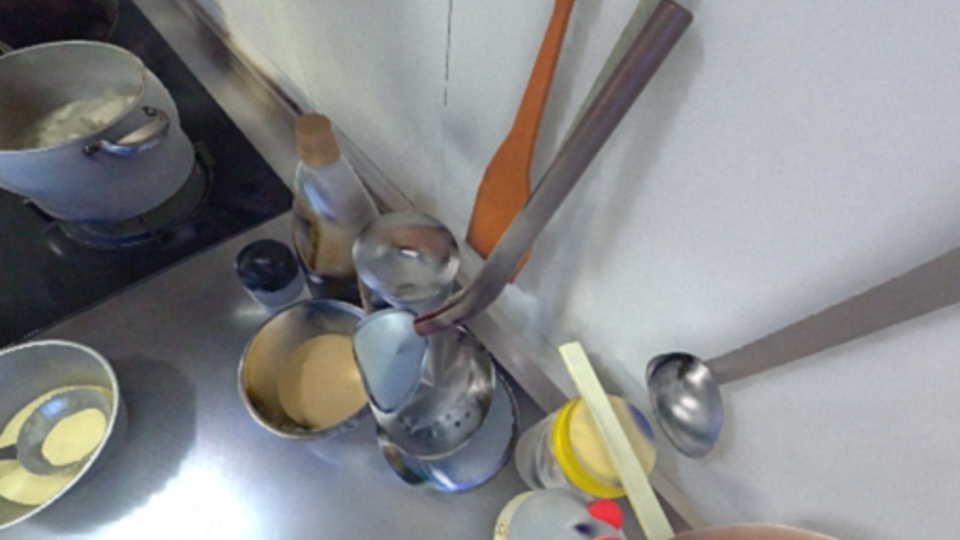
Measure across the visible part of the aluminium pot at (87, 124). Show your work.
True span ~ 22.7 cm
Edge pixels: (57, 217), (66, 41)
Apparent span = sqrt((66 - 57)**2 + (217 - 41)**2) = 176 px
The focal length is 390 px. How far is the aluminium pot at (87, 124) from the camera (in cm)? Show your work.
Depth = focal length * true span / apparent span = 390 * 22.7 / 176 = 50.3 cm
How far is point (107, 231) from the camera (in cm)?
55.1
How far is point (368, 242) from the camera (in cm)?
36.6
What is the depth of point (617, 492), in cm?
30.3
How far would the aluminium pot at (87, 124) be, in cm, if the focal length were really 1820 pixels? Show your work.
Depth = focal length * true span / apparent span = 1820 * 22.7 / 176 = 234.7 cm
